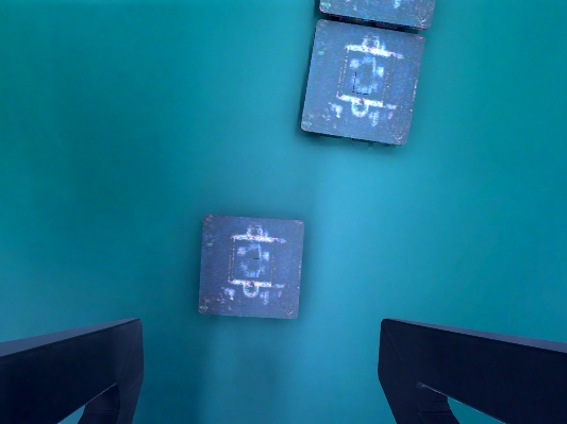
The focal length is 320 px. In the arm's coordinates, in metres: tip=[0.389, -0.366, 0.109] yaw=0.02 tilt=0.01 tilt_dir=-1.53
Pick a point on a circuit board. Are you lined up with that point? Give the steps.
Circuit board: at (243, 283)
Where the gripper would land: (250, 272)
Error right in the picture ≈ -0.003 m
Error up in the picture ≈ -0.005 m
Picture right, in the arm's axes = (cos(yaw), sin(yaw)) = (cos(0.02), sin(0.02)) = (1.000, 0.020)
Picture up, in the arm's axes = (-sin(yaw), cos(yaw)) = (-0.020, 1.000)
Move = error right × picture right + error up × picture up = -0.003 × (1.000, 0.020) + (-0.005) × (-0.020, 1.000) = (-0.003, -0.005) m
Target = tip + move = (0.389, -0.366) + (-0.003, -0.005) = (0.386, -0.371) m
Distance to move = √((-0.003)² + (-0.005)²) = 0.006 m
Lined up (within 0.02 m)? 0.006 < 0.02, so yes
